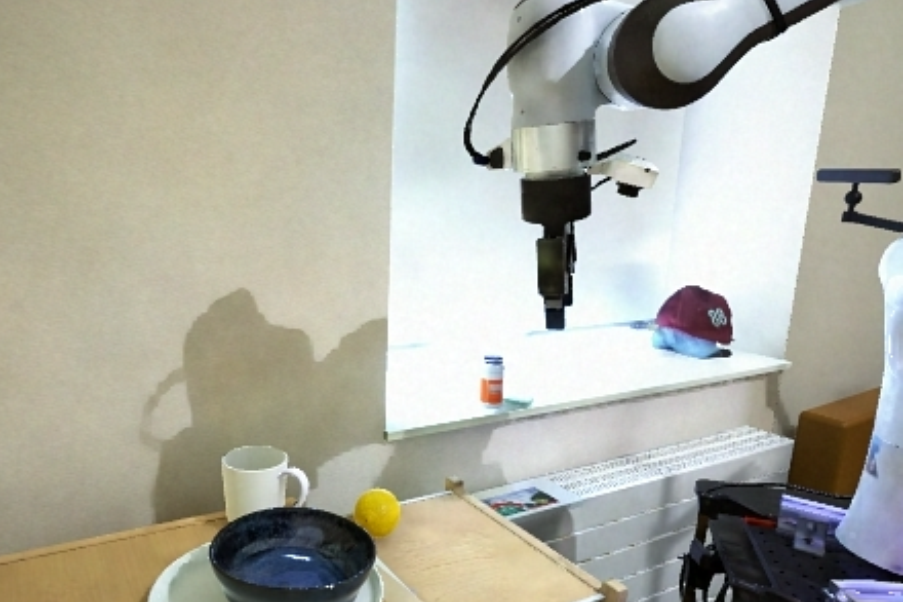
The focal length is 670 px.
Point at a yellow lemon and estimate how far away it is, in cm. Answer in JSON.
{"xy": [384, 520], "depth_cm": 97.4}
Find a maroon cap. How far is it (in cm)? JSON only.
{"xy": [698, 307], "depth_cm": 177.4}
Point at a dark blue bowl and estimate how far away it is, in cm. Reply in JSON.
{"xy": [302, 547], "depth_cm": 84.8}
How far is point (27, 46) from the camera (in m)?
0.84
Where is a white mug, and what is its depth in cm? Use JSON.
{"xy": [259, 479], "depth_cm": 90.4}
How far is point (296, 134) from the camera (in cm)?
103.1
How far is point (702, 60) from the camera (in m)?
0.57
